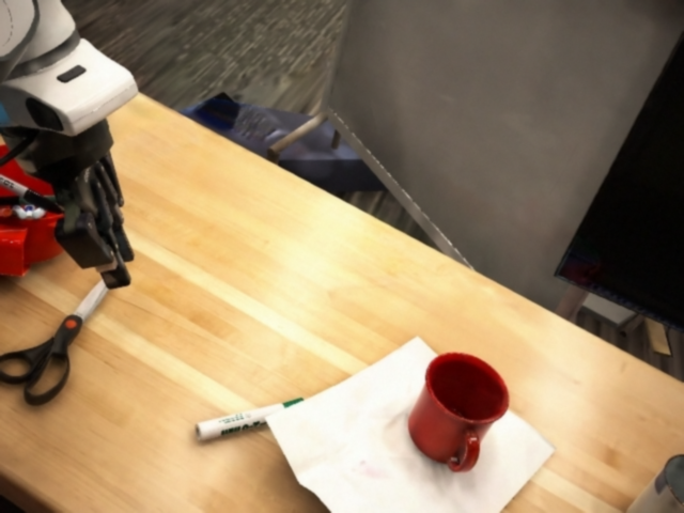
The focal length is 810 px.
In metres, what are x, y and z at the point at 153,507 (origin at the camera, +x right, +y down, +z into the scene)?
(-0.169, 0.225, 0.727)

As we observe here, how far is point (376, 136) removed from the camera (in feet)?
8.420

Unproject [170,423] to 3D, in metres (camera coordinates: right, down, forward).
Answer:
(-0.169, 0.165, 0.797)

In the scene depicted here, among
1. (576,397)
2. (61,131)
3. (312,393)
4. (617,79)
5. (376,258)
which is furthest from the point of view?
(617,79)

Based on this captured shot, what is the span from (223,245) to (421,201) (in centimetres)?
148.0

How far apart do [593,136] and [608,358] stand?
0.944 m

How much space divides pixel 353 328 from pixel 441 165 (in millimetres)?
1434

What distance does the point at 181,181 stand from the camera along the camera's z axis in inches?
42.82

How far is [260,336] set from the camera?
91.4cm

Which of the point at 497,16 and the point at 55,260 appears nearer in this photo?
the point at 55,260

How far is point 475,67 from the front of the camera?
2.140m

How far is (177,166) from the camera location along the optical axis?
1110mm

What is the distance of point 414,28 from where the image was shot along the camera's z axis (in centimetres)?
231.8

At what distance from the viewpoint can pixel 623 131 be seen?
70.32 inches

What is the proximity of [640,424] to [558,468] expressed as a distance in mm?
148

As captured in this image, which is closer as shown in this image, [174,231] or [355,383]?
[355,383]

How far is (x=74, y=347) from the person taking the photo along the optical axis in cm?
83.7
